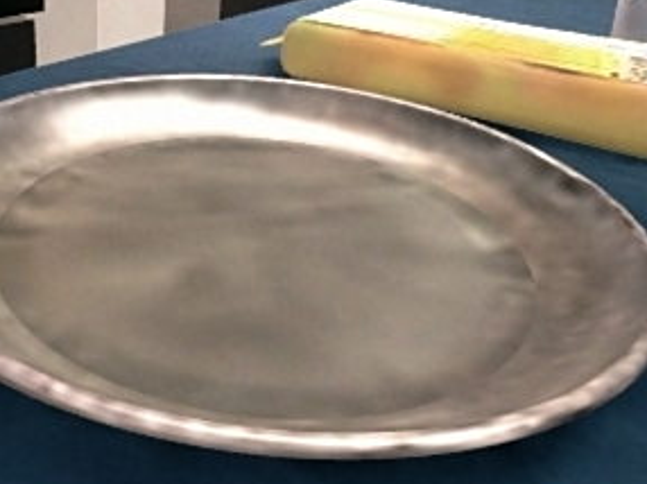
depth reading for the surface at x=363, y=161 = 7.0 inches.
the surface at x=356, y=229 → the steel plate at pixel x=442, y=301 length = 1.1 inches.
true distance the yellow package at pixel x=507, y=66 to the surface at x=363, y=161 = 2.7 inches.
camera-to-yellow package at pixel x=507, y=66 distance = 8.5 inches.
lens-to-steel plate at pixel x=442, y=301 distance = 5.0 inches.
